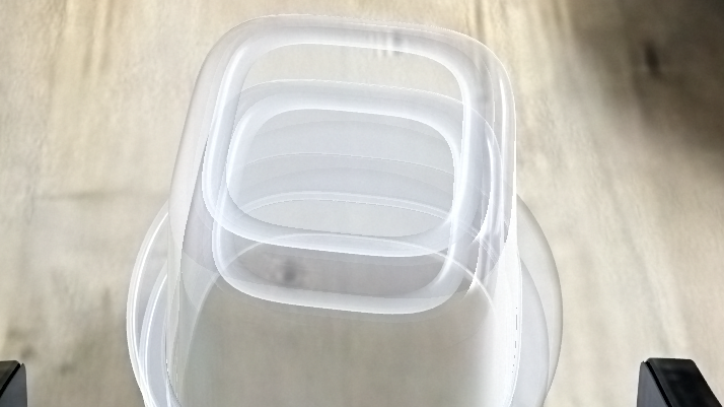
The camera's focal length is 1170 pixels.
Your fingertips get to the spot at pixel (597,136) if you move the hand 6.0 centimetres to the right, 1.4 centimetres up and 9.1 centimetres forward.
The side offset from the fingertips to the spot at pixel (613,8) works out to 6.9 centimetres to the right.
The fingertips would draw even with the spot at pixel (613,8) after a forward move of 12.1 centimetres.
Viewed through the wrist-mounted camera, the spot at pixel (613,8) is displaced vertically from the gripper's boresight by 3.8 centimetres up.
